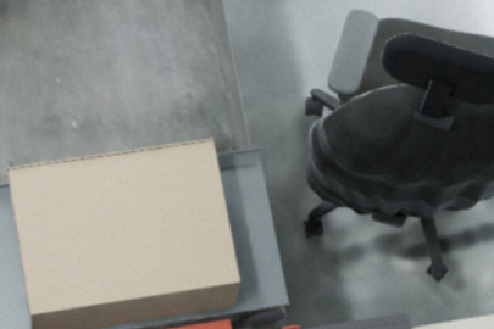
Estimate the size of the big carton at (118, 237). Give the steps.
True span ≈ 48.2 cm
Edge pixels: (18, 253), (229, 220)
Span in the image = sqrt((229 - 18)^2 + (253 - 220)^2) = 214 px
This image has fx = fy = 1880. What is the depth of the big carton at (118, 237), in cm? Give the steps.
Distance = focal length * true span / span in the image = 1880 * 48.2 / 214 = 423.4 cm
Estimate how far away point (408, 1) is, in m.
5.712
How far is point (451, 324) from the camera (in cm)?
451.5
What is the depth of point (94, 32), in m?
4.663
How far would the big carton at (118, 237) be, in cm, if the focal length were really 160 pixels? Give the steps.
Distance = focal length * true span / span in the image = 160 * 48.2 / 214 = 36.0 cm
